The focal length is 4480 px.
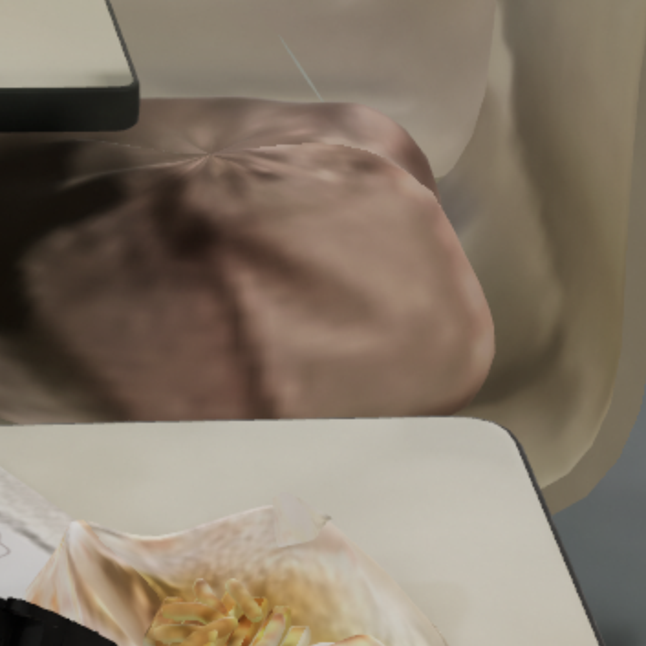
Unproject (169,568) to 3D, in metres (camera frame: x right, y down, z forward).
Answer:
(-0.064, 0.102, 1.857)

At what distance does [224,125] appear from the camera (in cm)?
282.4

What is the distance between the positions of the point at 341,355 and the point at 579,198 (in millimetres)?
224

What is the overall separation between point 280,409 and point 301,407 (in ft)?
0.04

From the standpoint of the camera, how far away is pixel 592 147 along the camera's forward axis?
2776mm

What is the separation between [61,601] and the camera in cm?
179.2

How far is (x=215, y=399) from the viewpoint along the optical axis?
265.9 cm

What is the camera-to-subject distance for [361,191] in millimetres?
2743

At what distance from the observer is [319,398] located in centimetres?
267.5

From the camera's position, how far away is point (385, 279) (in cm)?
269.1

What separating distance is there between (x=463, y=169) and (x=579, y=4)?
25.1 cm

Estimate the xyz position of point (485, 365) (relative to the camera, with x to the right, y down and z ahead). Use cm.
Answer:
(9.9, 2.6, 273.3)

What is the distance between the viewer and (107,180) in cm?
274.8

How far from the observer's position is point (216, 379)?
8.715 feet

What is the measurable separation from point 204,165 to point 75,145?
0.292ft

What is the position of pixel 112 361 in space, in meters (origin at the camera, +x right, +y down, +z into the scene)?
(-0.125, 0.023, 2.660)

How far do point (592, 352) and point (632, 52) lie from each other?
0.20 meters

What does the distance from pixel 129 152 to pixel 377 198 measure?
6.46 inches
